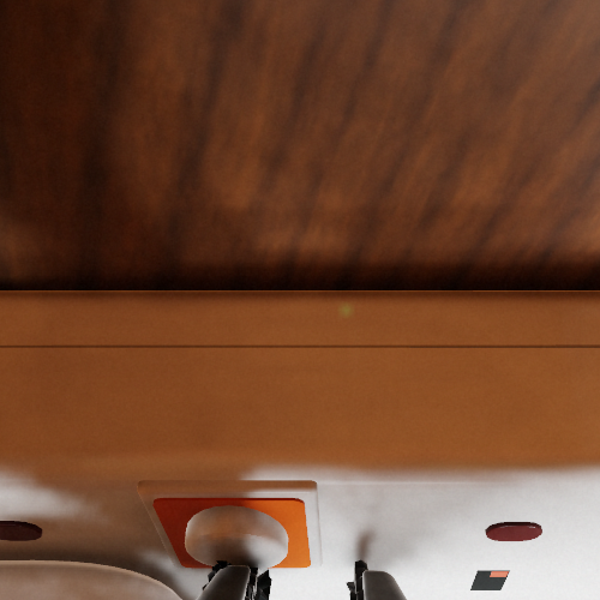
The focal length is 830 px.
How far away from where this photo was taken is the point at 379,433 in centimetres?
8.3

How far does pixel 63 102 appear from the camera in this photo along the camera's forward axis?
2.95 inches

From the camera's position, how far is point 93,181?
8.3 centimetres

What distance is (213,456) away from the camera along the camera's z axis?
82mm

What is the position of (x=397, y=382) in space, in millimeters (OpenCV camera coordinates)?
(10, 9, 86)

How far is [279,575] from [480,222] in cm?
5.1

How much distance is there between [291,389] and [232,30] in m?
0.037

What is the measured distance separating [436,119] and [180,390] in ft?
0.124

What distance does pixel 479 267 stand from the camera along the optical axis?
92 mm

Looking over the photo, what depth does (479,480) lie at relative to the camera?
0.080 meters

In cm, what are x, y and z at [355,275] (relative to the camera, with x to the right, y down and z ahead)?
(0.6, -0.3, 9.4)

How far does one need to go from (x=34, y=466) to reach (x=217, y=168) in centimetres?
3.4

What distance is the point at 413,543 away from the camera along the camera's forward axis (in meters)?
0.094

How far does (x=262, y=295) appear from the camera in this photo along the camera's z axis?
3.69 inches

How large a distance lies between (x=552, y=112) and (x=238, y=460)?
4.4 centimetres

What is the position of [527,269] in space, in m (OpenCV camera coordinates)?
(0.026, -0.003, 0.092)

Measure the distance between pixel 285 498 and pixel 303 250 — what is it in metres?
0.026

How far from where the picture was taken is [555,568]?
0.327 feet
